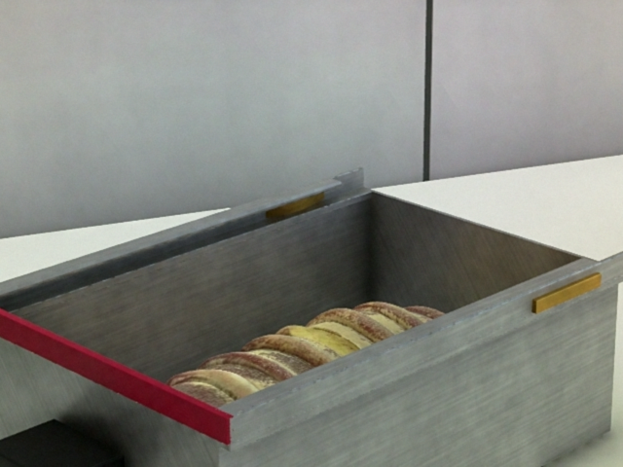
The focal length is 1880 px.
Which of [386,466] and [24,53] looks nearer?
[386,466]

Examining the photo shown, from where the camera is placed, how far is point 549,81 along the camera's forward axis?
0.977 metres

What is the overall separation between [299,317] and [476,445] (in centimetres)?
12.5

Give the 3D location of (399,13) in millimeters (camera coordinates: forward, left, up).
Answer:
(932, -44, 109)

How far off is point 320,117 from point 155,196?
0.301ft

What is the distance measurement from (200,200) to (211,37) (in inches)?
3.23

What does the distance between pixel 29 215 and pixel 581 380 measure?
1.081ft

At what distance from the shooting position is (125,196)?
91.0 centimetres

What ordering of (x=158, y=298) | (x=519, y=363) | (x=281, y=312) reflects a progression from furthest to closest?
(x=281, y=312), (x=158, y=298), (x=519, y=363)

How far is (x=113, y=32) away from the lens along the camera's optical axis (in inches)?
34.66

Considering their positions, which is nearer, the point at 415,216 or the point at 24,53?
the point at 415,216

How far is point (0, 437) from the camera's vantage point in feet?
2.055

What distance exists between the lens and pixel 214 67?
2.969 ft

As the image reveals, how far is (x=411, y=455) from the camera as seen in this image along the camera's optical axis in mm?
606

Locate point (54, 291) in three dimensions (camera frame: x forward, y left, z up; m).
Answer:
(0.645, 0.088, -0.020)

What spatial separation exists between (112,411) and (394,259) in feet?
0.648

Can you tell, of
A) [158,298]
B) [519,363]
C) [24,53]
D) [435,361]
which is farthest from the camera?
[24,53]

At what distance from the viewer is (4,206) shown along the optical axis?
2.913ft

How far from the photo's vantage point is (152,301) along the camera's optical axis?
675 mm

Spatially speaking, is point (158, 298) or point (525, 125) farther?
point (525, 125)

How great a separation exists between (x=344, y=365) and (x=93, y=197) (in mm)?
360

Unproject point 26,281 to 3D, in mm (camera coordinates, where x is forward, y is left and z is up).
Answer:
(632, 96, -16)

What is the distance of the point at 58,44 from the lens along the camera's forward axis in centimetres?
87.2
